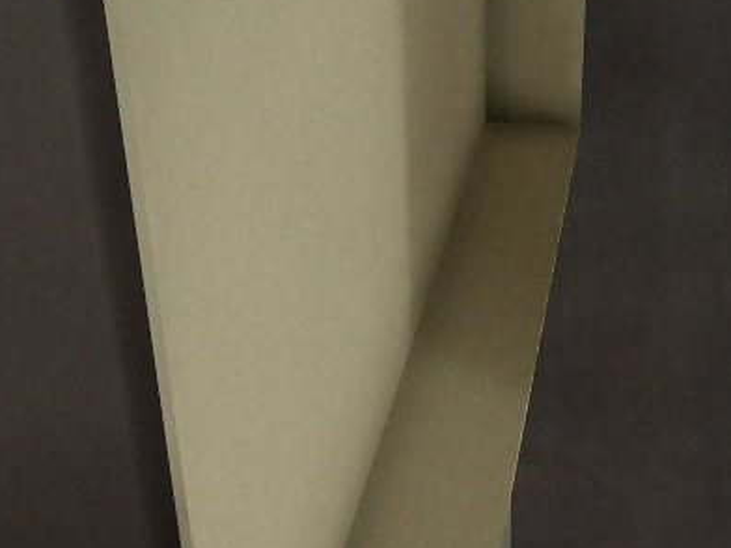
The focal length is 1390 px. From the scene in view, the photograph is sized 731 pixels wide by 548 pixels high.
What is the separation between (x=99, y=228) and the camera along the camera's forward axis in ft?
0.213

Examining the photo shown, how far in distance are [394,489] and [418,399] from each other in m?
0.030

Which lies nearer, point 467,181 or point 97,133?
point 97,133

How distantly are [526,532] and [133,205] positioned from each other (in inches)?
39.20

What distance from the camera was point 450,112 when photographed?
350mm

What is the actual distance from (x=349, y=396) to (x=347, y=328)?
14 mm

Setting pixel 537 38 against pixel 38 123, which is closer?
pixel 38 123

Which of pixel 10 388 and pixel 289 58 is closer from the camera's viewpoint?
pixel 10 388

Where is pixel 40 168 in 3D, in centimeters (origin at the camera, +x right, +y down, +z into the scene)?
(-1.5, -0.5, 6.4)

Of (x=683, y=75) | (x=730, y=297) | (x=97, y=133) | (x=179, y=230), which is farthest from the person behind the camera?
(x=730, y=297)

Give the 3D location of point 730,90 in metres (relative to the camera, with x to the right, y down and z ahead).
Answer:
(0.212, -0.107, 0.808)

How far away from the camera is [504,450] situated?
0.282 meters

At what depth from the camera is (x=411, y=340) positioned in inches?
12.45

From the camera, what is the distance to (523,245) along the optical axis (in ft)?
1.163

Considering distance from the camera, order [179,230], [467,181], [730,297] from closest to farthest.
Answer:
[179,230]
[467,181]
[730,297]

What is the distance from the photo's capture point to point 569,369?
3.090 feet

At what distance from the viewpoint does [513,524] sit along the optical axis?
3.380 ft

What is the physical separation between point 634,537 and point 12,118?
993 millimetres

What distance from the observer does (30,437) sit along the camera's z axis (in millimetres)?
73

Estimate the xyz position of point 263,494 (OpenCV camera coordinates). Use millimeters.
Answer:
(-15, 32, 200)

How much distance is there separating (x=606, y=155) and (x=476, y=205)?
491mm

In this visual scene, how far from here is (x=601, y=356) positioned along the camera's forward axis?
0.930 m
